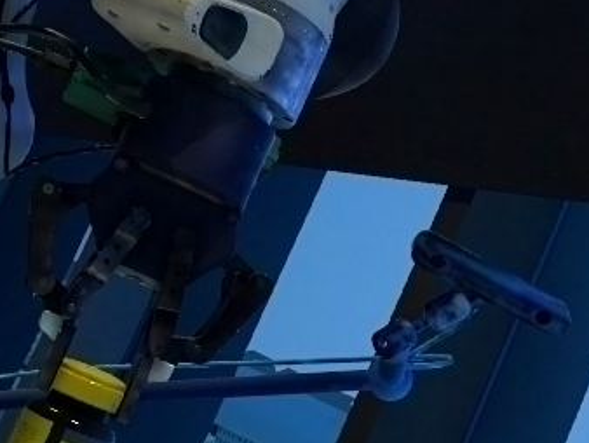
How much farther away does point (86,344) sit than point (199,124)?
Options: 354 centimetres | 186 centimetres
186 centimetres
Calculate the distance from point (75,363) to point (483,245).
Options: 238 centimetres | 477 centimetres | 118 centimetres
118 centimetres
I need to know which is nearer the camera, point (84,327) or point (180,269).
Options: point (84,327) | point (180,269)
point (180,269)
